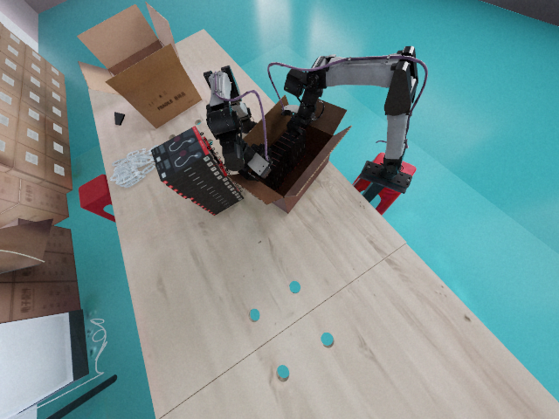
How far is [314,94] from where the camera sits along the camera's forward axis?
1.886ft

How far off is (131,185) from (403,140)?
1.406 meters

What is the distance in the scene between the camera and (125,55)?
108.4 centimetres

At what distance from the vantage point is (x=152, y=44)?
111.4 centimetres

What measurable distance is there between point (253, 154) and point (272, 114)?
0.237m

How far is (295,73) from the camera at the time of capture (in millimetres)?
557

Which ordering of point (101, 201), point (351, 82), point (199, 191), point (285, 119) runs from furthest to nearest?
point (101, 201)
point (285, 119)
point (199, 191)
point (351, 82)

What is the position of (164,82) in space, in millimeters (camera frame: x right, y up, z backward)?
(-702, 777, -1016)

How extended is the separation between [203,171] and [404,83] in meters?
0.639

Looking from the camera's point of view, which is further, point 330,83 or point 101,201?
point 101,201

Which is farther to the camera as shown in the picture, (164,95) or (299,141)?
(164,95)

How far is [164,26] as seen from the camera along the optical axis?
0.918m

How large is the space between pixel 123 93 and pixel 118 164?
42.6 centimetres

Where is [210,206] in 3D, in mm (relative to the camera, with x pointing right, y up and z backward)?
(-325, 15, -789)

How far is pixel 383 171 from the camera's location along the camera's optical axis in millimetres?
741

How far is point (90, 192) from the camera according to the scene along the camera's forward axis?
1.423 meters

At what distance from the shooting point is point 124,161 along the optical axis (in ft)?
3.573
